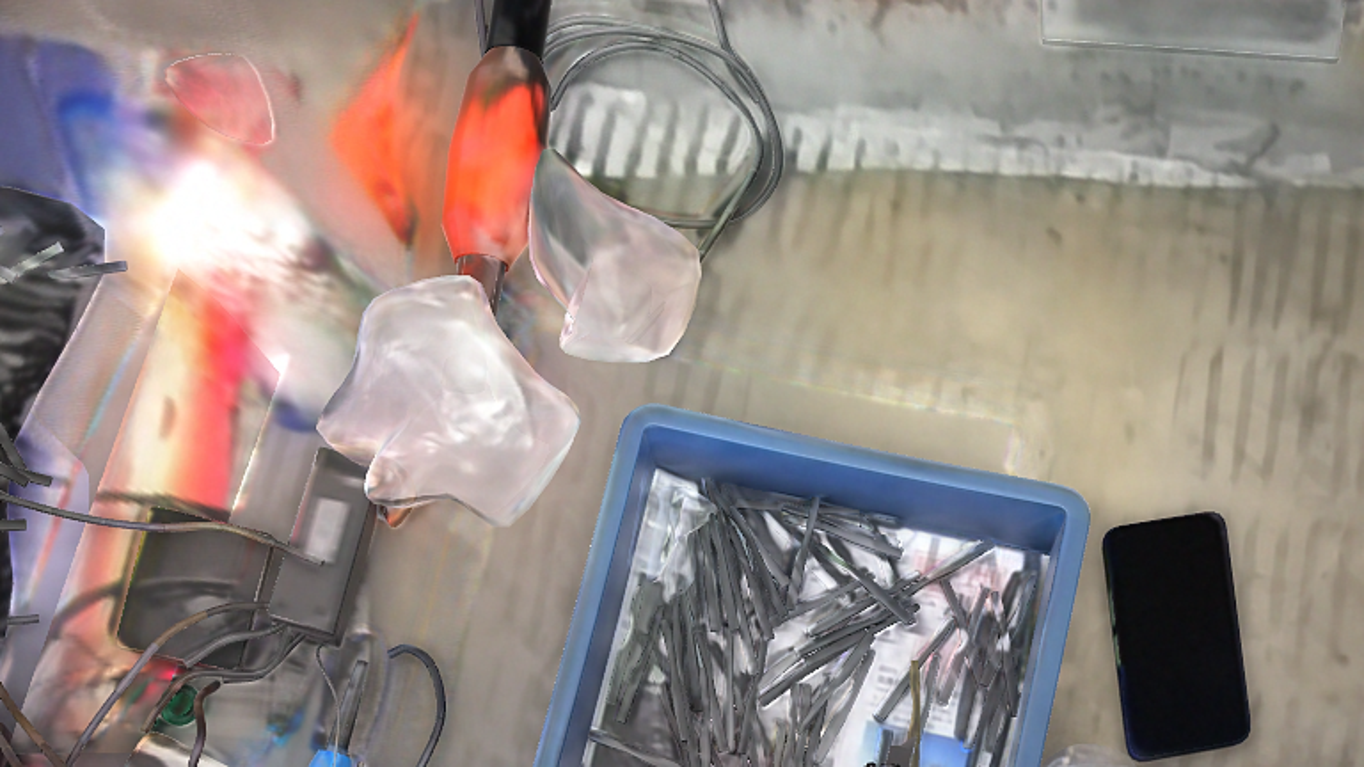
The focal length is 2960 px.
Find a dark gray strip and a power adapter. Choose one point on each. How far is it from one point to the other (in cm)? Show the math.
Dark gray strip: pixel (745, 533), depth ≈ 184.3 cm
Power adapter: pixel (324, 515), depth ≈ 184.4 cm
Gap in the image plane ≈ 26.3 cm
Depth gap = 184.4 - 184.3 = 0.1 cm
Distance = √(gap in the image plane² + depth gap²) = √(26.3² + 0.1²) = 26.3 cm
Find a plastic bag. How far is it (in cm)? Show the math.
Location: (428, 345)
Edges: (363, 312), (521, 514)
Apparent span = √((521 - 363)² + (514 - 312)²) = 256 px
Physical span ≈ 16.5 cm
Depth = focal length × physical span / apparent span = 2960 × 16.5 / 256 = 190.8 cm
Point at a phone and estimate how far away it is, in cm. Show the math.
Location: (1190, 636)
Edges: (1161, 518), (1190, 754)
Apparent span = √((1190 - 1161)² + (754 - 518)²) = 238 px
Physical span ≈ 15.0 cm
Depth = focal length × physical span / apparent span = 2960 × 15.0 / 238 = 186.6 cm
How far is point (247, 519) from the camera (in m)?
1.88
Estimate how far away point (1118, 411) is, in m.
1.88
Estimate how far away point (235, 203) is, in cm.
195.8
